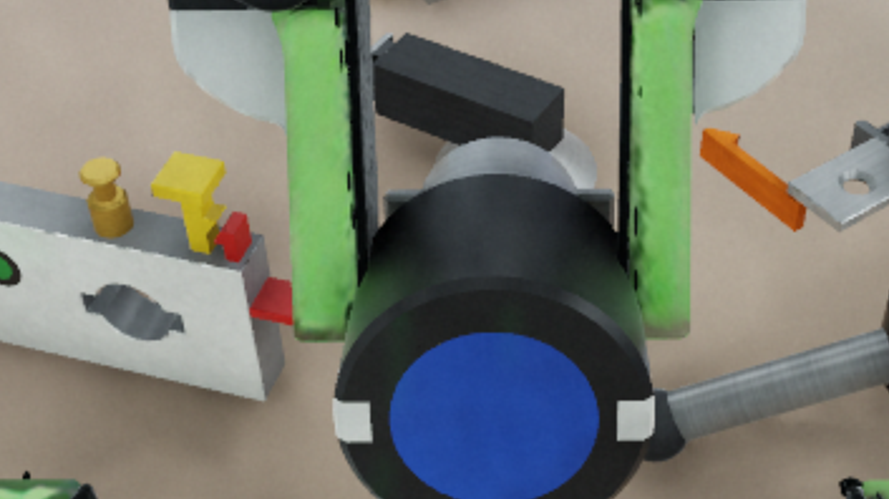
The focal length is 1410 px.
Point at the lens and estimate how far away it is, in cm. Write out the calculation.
Position in the image: (492, 270)
Endpoints: (345, 340), (644, 340)
Apparent size = 644 − 345 = 299 px
True size ≈ 3.1 cm
Depth = focal length × true size / apparent size = 1410 × 3.1 / 299 = 14.6 cm
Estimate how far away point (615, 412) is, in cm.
14.8
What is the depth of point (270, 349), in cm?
41.5
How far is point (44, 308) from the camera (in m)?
0.418
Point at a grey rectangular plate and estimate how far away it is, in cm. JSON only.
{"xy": [16, 270], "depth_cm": 40.9}
